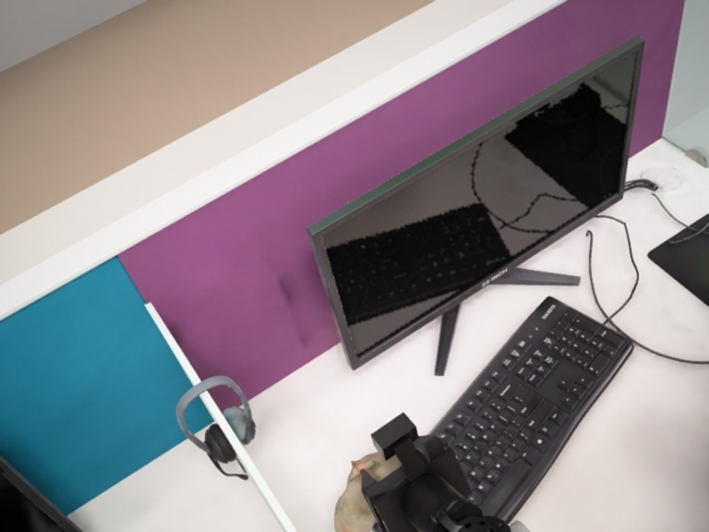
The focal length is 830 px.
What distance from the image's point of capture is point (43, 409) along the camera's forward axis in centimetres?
103.6

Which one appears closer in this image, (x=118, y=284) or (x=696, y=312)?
(x=118, y=284)

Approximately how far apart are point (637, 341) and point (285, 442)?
536 mm

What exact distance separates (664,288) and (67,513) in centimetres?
94.3

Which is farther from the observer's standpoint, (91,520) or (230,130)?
(230,130)

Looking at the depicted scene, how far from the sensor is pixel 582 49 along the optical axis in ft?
3.90

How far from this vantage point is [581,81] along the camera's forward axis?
1037 mm

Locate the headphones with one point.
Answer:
[244,422]

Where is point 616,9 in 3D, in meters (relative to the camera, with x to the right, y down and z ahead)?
(0.370, -0.362, 1.174)

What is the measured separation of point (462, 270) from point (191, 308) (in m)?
0.38

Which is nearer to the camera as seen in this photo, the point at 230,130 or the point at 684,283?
the point at 684,283

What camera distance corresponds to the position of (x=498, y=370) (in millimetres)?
1202

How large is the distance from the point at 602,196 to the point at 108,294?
0.73 metres

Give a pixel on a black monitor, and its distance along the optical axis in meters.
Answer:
[569,126], 1.086 meters

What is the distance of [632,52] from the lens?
105.8cm

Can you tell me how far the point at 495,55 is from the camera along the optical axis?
1.09m

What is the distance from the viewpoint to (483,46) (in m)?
1.07

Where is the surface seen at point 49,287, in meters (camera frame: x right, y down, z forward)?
(-0.337, 0.024, 0.918)

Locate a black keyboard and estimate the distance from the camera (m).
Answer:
[503, 436], 1.141 m

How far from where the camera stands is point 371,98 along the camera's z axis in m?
1.03
